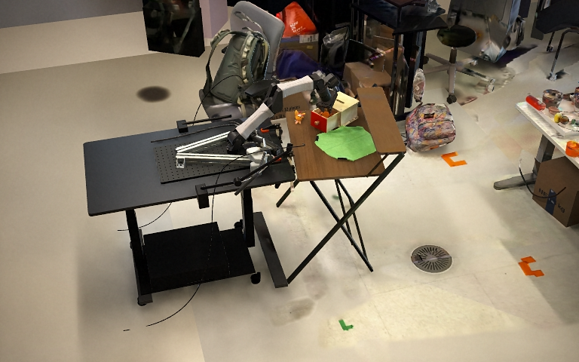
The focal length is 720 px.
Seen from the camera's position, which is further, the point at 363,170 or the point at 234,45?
the point at 234,45

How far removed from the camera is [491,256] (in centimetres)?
414.7

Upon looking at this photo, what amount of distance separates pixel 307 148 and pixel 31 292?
1.707 meters

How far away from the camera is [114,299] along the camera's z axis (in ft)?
12.818

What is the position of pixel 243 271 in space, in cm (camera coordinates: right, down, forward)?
(-24.8, 49.0, 392.7)

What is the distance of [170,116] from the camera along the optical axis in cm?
538.4

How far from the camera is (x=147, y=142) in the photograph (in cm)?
379.1

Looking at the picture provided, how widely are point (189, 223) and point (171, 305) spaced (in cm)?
67.5

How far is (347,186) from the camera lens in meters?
4.683

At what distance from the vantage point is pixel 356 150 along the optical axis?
3763 millimetres

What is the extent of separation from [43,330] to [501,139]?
10.716ft

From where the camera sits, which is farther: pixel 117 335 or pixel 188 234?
pixel 188 234

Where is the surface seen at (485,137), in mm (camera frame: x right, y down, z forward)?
(1388, -308, 5121)

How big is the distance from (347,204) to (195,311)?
1.238 metres

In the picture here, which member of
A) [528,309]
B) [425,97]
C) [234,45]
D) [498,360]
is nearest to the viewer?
[498,360]

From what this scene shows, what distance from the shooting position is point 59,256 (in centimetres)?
418.6

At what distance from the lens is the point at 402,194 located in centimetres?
461.5
